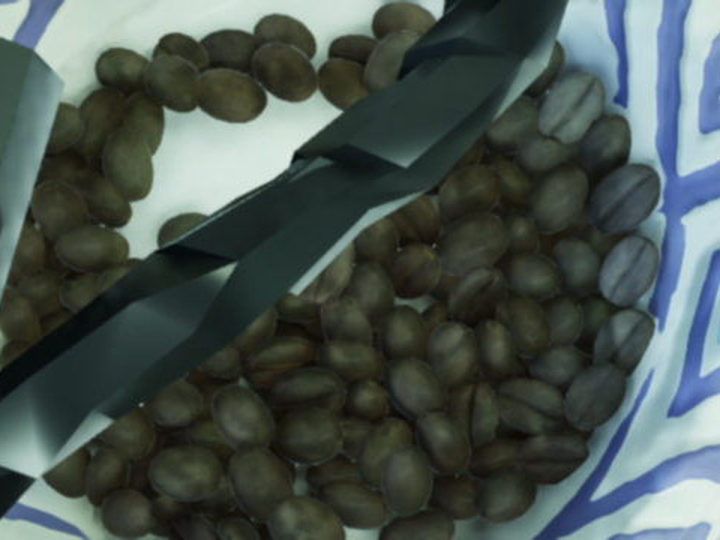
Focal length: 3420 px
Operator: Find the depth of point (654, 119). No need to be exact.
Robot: approximately 52 cm
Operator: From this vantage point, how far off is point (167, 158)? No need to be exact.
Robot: approximately 54 cm
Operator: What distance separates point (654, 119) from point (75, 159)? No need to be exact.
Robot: approximately 9 cm
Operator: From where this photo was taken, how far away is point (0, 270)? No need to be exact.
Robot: approximately 37 cm
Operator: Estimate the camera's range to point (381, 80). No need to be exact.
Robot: approximately 53 cm
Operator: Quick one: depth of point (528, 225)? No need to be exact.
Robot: approximately 52 cm
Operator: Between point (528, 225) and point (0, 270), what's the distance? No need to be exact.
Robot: approximately 17 cm
